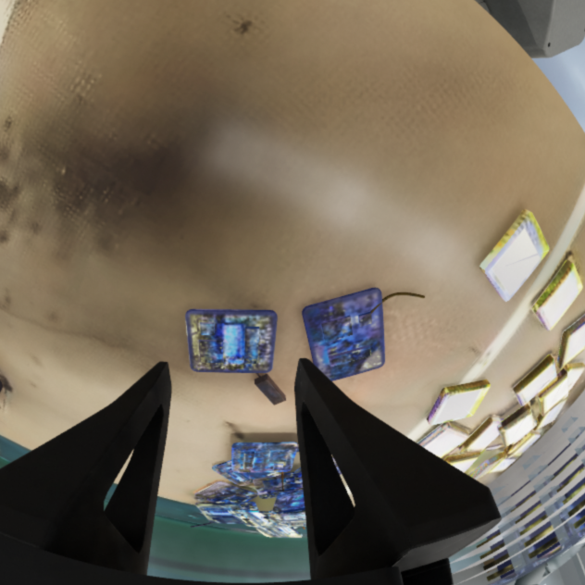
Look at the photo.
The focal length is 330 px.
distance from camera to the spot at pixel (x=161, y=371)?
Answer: 9.5 centimeters
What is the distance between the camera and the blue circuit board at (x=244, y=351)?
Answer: 12.1 centimeters
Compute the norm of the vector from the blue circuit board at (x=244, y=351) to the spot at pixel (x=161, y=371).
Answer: 3.5 centimeters
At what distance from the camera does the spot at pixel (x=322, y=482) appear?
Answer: 8.7 centimeters
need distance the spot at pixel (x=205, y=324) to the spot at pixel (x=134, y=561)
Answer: 8.1 centimeters
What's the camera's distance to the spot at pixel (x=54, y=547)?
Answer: 2.9 centimeters
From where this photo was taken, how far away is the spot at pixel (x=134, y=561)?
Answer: 6.1 centimeters
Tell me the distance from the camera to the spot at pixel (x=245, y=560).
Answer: 30.1 centimeters
